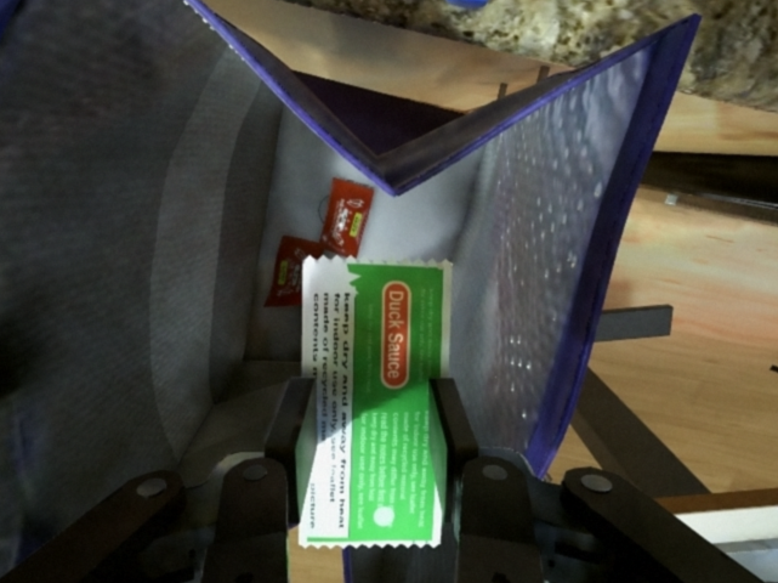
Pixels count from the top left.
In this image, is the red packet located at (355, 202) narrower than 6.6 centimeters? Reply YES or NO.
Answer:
YES.
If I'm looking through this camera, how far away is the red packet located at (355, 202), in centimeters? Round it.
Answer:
Roughly 49 centimeters.
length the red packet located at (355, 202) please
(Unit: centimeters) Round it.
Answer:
Roughly 8 centimeters.
